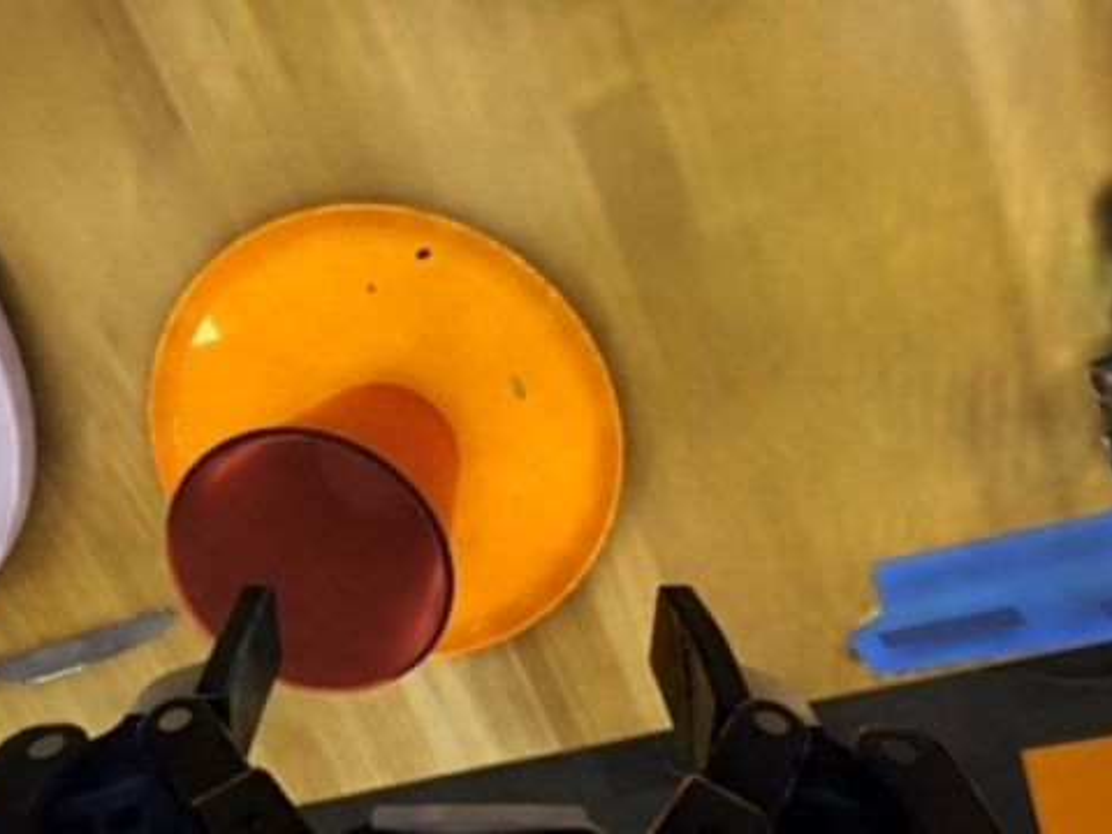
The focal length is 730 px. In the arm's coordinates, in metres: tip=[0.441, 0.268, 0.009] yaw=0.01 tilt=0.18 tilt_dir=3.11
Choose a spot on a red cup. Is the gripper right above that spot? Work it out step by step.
Red cup: at (332, 561)
Going straight down, the gripper lands at: (507, 453)
Offset right in the picture ~ -0.056 m
Offset up in the picture ~ -0.031 m
Picture right, in the arm's axes = (cos(yaw), sin(yaw)) = (cos(0.01), sin(0.01)) = (1.000, 0.010)
Picture up, in the arm's axes = (-sin(yaw), cos(yaw)) = (-0.010, 1.000)
Move = offset right * picture right + offset up * picture up = -0.056 * (1.000, 0.010) + (-0.031) * (-0.010, 1.000) = (-0.056, -0.032) m
Target = tip + move = (0.441, 0.268) + (-0.056, -0.032) = (0.385, 0.236) m
Length of the move = sqrt((-0.056)**2 + (-0.032)**2) = 0.064 m
Lined up (within 0.02 m)? 0.064 >= 0.02, so no
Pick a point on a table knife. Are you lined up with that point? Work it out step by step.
Table knife: at (116, 640)
Going straight down, the gripper lands at: (507, 453)
Offset right in the picture ~ -0.176 m
Offset up in the picture ~ -0.107 m
Picture right, in the arm's axes = (cos(yaw), sin(yaw)) = (cos(0.01), sin(0.01)) = (1.000, 0.010)
Picture up, in the arm's axes = (-sin(yaw), cos(yaw)) = (-0.010, 1.000)
Move = offset right * picture right + offset up * picture up = -0.176 * (1.000, 0.010) + (-0.107) * (-0.010, 1.000) = (-0.175, -0.109) m
Target = tip + move = (0.441, 0.268) + (-0.175, -0.109) = (0.266, 0.159) m
Length of the move = sqrt((-0.175)**2 + (-0.109)**2) = 0.206 m
Lined up (within 0.02 m)? 0.206 >= 0.02, so no
